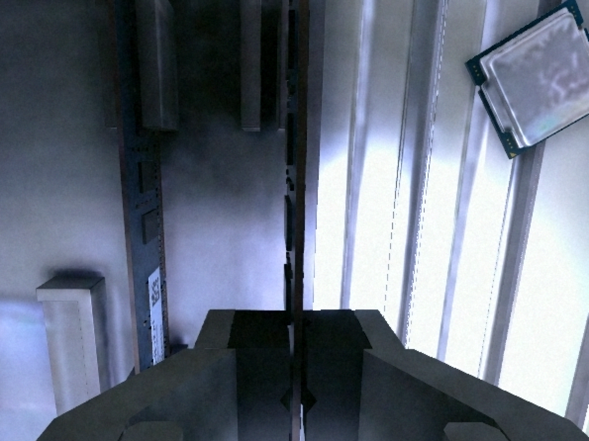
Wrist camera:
> What side-to-side motion aligns the claw with the silver cpu chip in m?
right: 0.077 m
> Vertical misalignment, gripper frame, to the silver cpu chip: how much and which way in m?
up: 0.062 m
> Looking down the gripper's axis, how far ahead of the tips is the silver cpu chip in m?
0.060 m
